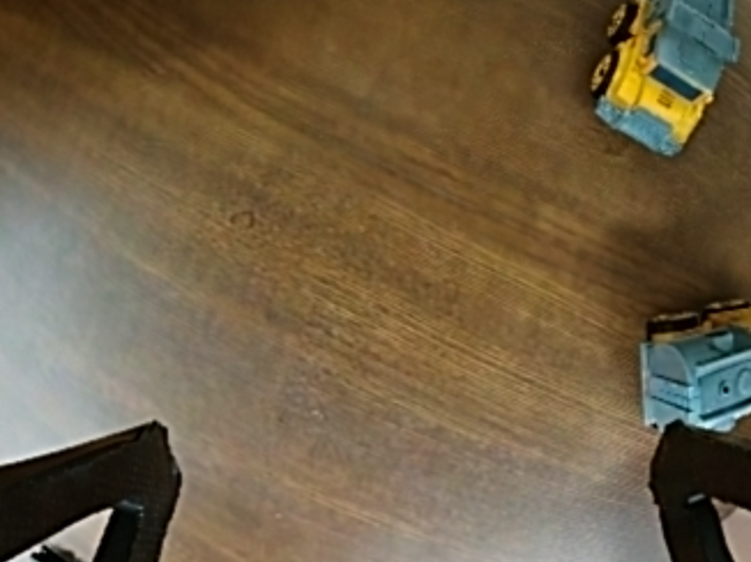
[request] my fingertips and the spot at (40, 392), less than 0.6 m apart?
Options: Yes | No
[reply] Yes
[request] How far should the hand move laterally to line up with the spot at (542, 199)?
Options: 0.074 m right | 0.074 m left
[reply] 0.074 m right
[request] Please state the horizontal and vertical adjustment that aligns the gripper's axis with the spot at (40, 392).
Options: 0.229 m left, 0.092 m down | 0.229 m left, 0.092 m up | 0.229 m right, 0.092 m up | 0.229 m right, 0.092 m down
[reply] 0.229 m left, 0.092 m down
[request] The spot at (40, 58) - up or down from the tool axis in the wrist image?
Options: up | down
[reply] up
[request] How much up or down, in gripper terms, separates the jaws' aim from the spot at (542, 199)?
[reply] 0.018 m up
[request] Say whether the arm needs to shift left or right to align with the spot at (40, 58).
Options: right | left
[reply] left
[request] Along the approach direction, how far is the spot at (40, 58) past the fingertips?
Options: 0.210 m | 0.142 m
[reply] 0.210 m
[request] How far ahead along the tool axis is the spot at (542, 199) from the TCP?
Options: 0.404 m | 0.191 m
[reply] 0.191 m
